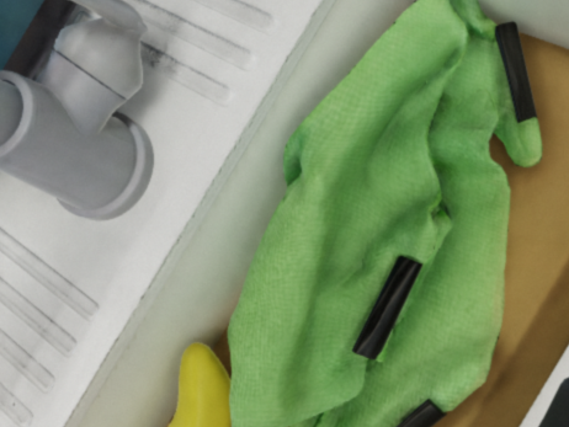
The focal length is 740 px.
farthest of the green towel at (x=375, y=342) and the tap lever at (x=97, y=38):
the green towel
the surface at (x=56, y=297) range from camera:
0.324 m
distance from the green towel at (x=375, y=342) to the tap lever at (x=97, y=38):
0.178 m
the surface at (x=280, y=346) depth from viewpoint:
0.326 m
depth to the surface at (x=461, y=211):
0.356 m
